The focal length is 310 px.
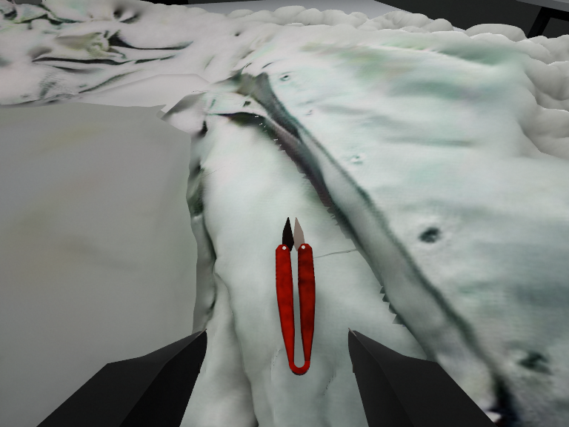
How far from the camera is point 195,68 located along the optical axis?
655 millimetres

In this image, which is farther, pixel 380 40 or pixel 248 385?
pixel 380 40

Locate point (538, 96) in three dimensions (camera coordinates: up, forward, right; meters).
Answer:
(0.146, 0.385, 0.319)

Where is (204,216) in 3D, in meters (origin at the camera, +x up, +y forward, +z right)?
(-0.003, 0.273, -0.071)

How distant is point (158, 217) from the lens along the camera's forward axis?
301 millimetres

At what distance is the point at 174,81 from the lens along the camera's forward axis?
621 millimetres

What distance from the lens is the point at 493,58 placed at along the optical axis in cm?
43.0

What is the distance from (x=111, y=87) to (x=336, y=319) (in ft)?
2.015

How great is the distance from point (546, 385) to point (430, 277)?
0.088 metres

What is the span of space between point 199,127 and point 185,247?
219 millimetres

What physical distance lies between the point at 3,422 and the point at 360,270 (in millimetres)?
245

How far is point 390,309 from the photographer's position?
211mm

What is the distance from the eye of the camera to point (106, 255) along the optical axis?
0.863 feet

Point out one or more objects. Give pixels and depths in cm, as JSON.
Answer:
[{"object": "red thread scissors", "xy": [307, 310], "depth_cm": 19.5}]

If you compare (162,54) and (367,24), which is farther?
(162,54)

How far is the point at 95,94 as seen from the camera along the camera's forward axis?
574 millimetres

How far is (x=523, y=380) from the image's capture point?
17.5 centimetres

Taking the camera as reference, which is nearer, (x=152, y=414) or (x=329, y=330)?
(x=152, y=414)
